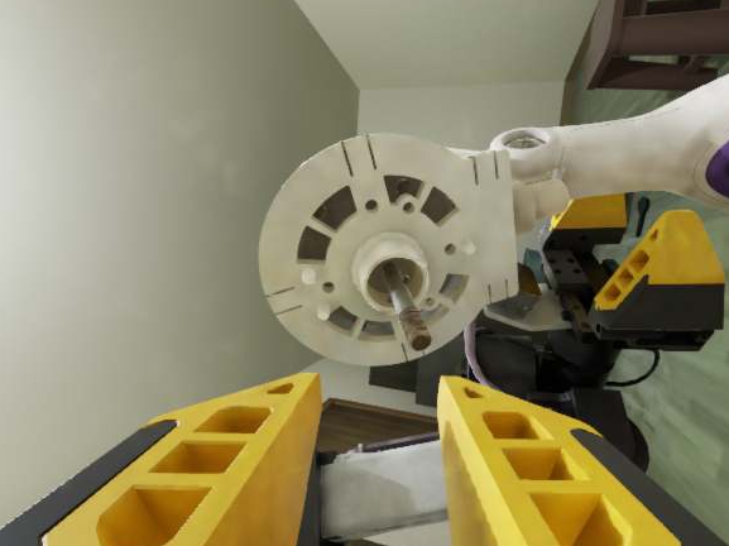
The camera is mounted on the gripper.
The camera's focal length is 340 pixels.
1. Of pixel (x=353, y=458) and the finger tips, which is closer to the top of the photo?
The finger tips.
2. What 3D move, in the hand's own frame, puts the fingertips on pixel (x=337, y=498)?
Left 38 millimeters; down 182 millimeters; forward 69 millimeters.
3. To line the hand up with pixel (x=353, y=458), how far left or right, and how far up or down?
Left 29 millimeters; down 176 millimeters.
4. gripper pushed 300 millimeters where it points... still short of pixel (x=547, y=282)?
No.
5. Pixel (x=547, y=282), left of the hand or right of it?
Right.
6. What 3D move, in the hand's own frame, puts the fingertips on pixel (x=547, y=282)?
Right 137 millimeters; down 68 millimeters; forward 184 millimeters.
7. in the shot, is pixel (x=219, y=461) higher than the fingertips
No.
